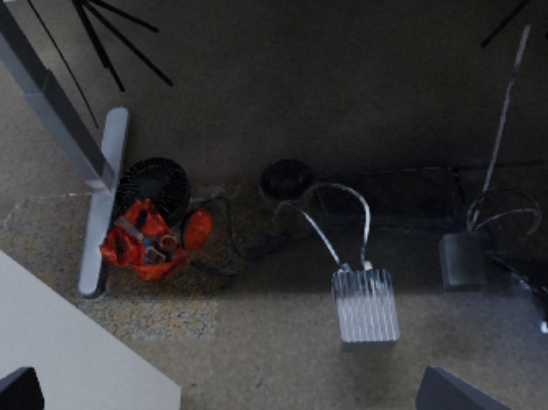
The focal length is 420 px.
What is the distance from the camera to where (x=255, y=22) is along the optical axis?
5.350ft

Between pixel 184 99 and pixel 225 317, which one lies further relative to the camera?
pixel 184 99

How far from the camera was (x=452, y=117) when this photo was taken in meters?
1.29

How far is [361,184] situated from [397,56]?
53.1 centimetres

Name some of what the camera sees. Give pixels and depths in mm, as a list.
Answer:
- orange bag [158, 246]: 1054 mm

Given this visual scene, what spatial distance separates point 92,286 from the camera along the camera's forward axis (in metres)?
1.02

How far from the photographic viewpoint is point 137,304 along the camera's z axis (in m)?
1.02

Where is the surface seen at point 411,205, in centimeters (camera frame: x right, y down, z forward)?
(32.0, 1.3, 108.6)

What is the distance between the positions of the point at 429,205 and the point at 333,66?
603mm

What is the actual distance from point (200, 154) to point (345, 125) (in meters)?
0.43

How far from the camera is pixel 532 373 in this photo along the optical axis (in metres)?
0.88

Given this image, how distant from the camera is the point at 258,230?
112.5 cm

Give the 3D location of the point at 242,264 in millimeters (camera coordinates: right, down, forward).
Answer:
(-88, 158, 1068)

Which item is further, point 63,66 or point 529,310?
point 63,66

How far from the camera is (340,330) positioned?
1.894ft

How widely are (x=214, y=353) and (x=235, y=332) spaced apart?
71 millimetres

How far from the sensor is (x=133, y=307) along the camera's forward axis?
101.7 centimetres

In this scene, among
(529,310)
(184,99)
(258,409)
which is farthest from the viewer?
(184,99)
